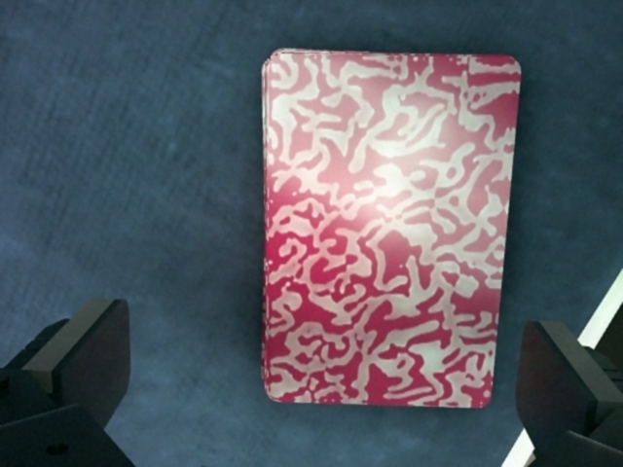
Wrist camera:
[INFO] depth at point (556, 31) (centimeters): 16.6
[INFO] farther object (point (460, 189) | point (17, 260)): point (17, 260)
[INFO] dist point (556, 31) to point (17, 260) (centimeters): 15.2
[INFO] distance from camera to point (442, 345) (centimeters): 17.1
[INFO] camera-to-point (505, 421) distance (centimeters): 19.2
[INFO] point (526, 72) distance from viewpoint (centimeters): 16.8
